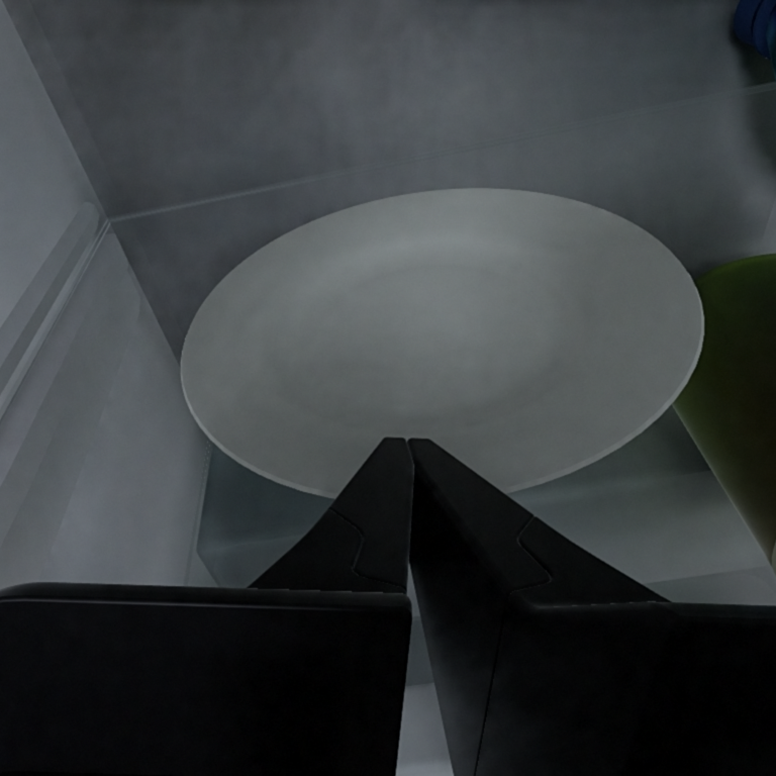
Does the surface at (x=261, y=353) appear on the right-hand side relative to the gripper?
[a] No
[b] Yes
a

Hey, is the hand aimed at the surface at (x=391, y=282) to within about 0.023 metres?
[a] No
[b] Yes
b

In the approach direction, what's the distance between the fingertips and the white round plate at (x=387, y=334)?
[a] 0.183 metres
[b] 0.090 metres
[c] 0.374 metres
[d] 0.763 metres
b

How far does the hand need to go straight ahead to be even with the surface at (x=261, y=353)?
[a] 0.147 metres
[b] 0.262 metres
[c] 0.083 metres
c

